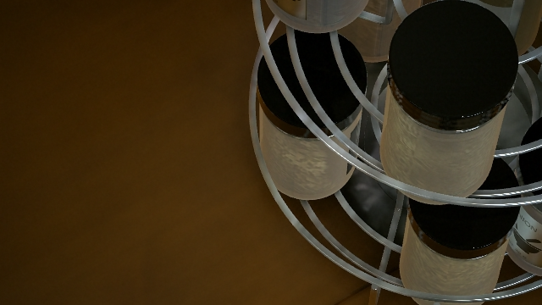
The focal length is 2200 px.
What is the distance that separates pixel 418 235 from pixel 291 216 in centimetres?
7.4

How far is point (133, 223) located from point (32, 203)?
0.152ft

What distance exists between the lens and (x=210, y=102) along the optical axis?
1.006 m

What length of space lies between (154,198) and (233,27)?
0.299 feet

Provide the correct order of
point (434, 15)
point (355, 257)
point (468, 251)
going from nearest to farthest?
1. point (434, 15)
2. point (468, 251)
3. point (355, 257)

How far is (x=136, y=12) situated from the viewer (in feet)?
3.350

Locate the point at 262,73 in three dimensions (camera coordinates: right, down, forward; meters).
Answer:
(-0.004, -0.032, 0.897)

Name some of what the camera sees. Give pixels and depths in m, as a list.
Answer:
- spice jar [428, 66]: 0.758 m
- wire spice rack [364, 197]: 0.983 m

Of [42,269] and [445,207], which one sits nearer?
[445,207]

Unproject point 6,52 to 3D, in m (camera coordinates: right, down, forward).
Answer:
(-0.122, -0.046, 1.013)

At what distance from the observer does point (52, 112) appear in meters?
1.003

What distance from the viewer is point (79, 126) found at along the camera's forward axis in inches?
39.40

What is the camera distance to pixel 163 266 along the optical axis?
978 mm

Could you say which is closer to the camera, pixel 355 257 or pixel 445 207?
pixel 445 207

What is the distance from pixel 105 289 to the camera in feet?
3.196

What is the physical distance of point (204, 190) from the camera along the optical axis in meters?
0.991

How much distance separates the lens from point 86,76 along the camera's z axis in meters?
1.009

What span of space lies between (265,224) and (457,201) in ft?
0.636
